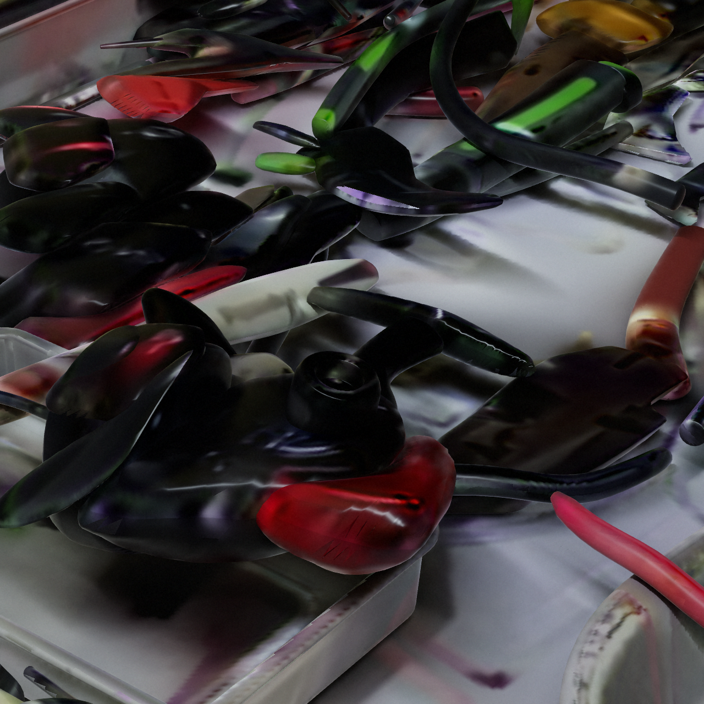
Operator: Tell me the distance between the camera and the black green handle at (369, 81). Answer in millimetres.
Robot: 572 mm.
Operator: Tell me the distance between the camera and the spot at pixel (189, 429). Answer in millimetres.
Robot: 392 mm.
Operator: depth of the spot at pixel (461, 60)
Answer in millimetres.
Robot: 598 mm.
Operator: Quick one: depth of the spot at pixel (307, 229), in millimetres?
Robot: 514 mm.
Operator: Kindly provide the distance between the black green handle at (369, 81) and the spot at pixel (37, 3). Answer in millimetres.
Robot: 107 mm.
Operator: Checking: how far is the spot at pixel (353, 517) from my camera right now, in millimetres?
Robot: 361 mm.
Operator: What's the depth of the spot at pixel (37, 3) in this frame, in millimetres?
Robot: 604 mm.
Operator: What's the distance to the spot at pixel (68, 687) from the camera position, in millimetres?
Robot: 382 mm.
